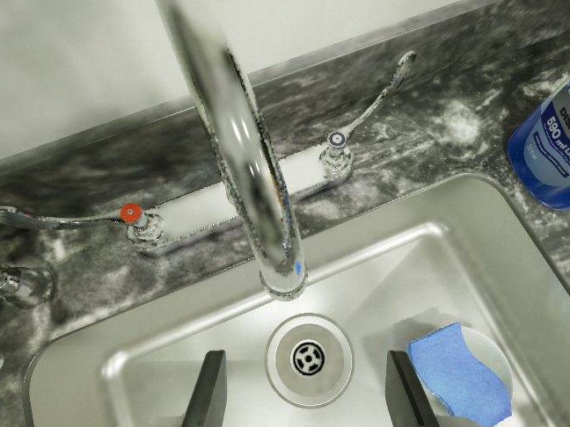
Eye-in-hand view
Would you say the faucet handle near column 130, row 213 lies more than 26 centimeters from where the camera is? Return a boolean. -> True
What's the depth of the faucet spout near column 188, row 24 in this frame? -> Approximately 11.5 centimeters.
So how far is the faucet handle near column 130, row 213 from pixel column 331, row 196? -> Looks like 20.4 centimeters.
